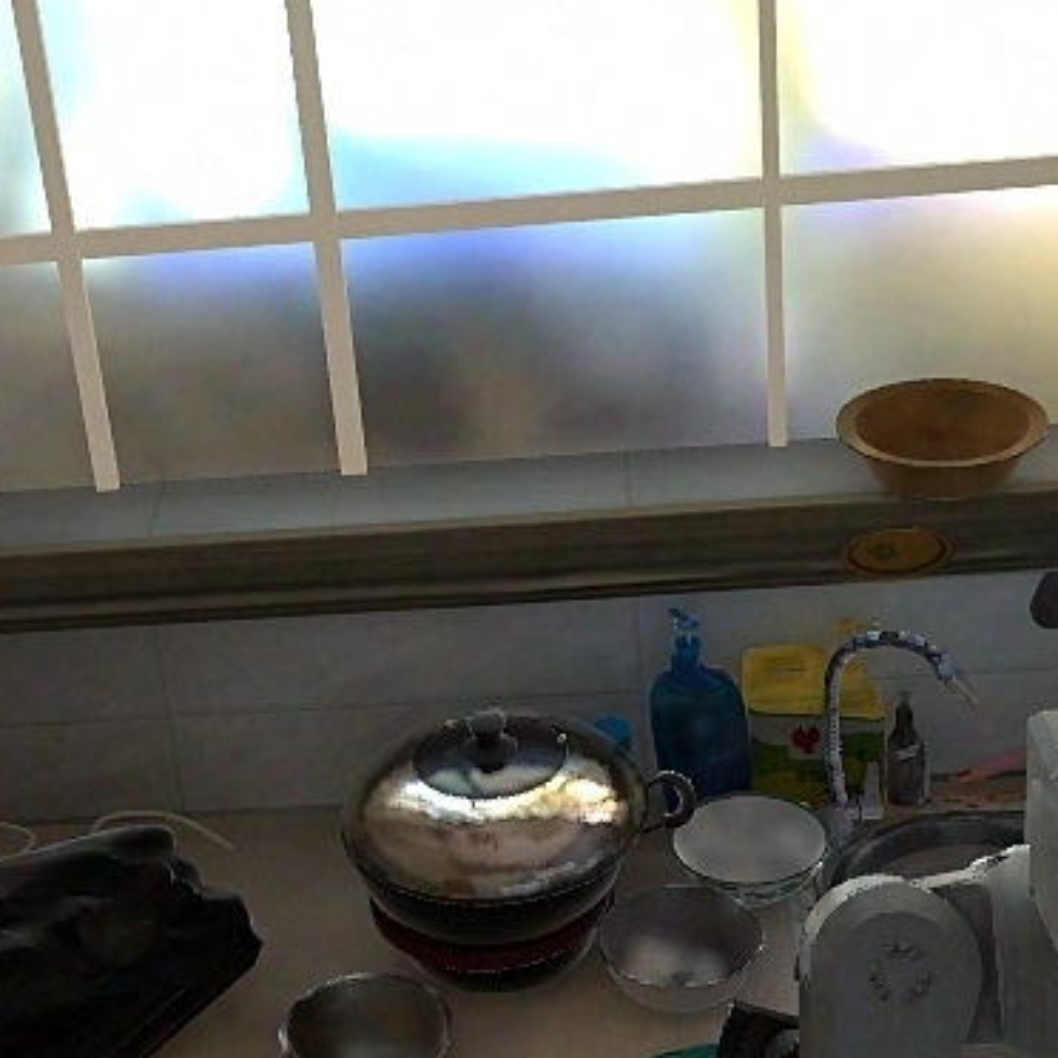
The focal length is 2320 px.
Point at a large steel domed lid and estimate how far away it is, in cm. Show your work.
Pixel: (416, 800)
Opposite edges: (344, 804), (648, 804)
Size in the image = 648 − 344 = 304 px
Real size ≈ 33.7 cm
Depth = focal length × real size ÷ size in the image = 2320 × 33.7 ÷ 304 = 257.2 cm
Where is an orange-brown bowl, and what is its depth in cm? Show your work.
Pixel: (954, 436)
Opposite edges: (842, 439), (1043, 439)
Size in the image = 1043 − 842 = 201 px
Real size ≈ 22.6 cm
Depth = focal length × real size ÷ size in the image = 2320 × 22.6 ÷ 201 = 260.9 cm
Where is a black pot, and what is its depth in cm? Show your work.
Pixel: (530, 951)
Opposite edges: (369, 907), (594, 930)
Size in the image = √((594 − 369)² + (930 − 907)²) = 226 px
Real size ≈ 25.5 cm
Depth = focal length × real size ÷ size in the image = 2320 × 25.5 ÷ 226 = 261.8 cm
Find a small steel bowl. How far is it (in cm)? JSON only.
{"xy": [342, 1042], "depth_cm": 254.5}
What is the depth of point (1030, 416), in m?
2.722
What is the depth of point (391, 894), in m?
2.528
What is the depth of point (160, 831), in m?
2.746
